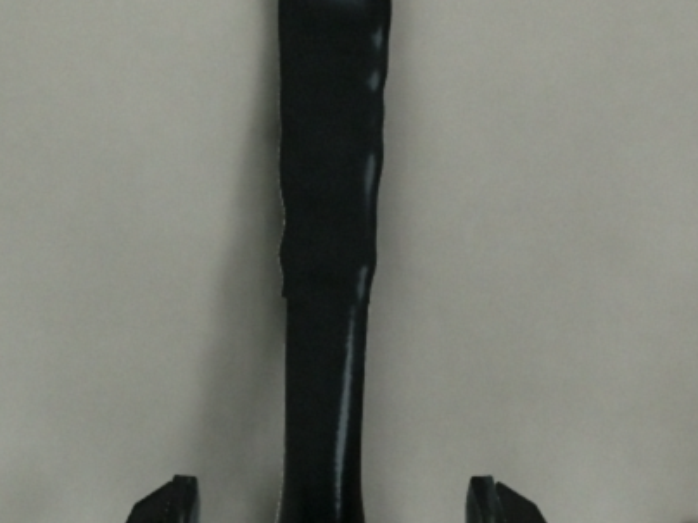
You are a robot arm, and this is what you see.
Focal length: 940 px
**Question:** How far is pixel (617, 458) located from pixel (306, 50)? I need it in centimeters.
**Answer:** 8.8

**Question:** What's the distance from my viewpoint to pixel (633, 183)? I need it in centimeters.
**Answer:** 16.0

**Question:** What's the distance from my viewpoint to pixel (232, 156)? I need it in centimeters.
**Answer:** 15.7

**Question:** what is distance of pixel (306, 50) to the camera
I need it in centimeters.
**Answer:** 15.0

**Question:** What's the camera depth reading for pixel (583, 454)? I need it in centimeters.
**Answer:** 16.5

**Question:** How far back from the lens is pixel (617, 458)? I need it in centimeters.
**Answer:** 16.6

